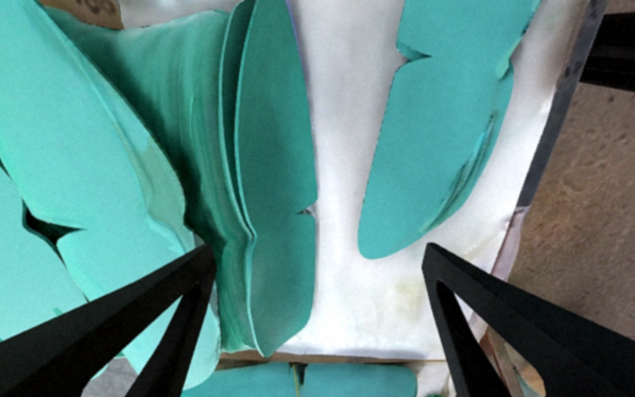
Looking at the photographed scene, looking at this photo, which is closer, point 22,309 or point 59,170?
point 59,170

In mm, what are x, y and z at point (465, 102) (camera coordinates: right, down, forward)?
(84, -54, 148)

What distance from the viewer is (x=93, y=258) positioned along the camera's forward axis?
6.26 inches

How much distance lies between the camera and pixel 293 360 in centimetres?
30.8

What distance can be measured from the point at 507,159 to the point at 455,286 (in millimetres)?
131

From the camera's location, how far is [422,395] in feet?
1.176

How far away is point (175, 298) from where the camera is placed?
0.088 metres

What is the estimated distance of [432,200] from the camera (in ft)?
0.594

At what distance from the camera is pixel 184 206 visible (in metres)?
0.139

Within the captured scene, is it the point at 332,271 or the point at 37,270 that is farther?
the point at 332,271

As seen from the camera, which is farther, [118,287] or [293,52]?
[118,287]

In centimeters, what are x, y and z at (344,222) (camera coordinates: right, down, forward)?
(2.3, 1.7, 21.0)

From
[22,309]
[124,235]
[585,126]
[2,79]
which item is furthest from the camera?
[585,126]

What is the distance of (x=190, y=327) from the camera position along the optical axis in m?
0.097

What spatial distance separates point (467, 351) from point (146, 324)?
95 mm

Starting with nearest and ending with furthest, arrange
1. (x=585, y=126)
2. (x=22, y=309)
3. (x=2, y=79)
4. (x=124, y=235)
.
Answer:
(x=2, y=79)
(x=124, y=235)
(x=22, y=309)
(x=585, y=126)

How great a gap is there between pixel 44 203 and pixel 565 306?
1994 mm

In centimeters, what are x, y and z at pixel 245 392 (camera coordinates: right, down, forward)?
(-6.8, 19.1, 28.7)

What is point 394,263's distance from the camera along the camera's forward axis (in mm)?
227

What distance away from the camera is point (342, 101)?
0.164 m

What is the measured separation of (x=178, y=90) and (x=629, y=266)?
6.417 feet

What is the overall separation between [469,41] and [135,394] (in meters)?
0.194

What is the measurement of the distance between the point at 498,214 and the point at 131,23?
0.848 ft
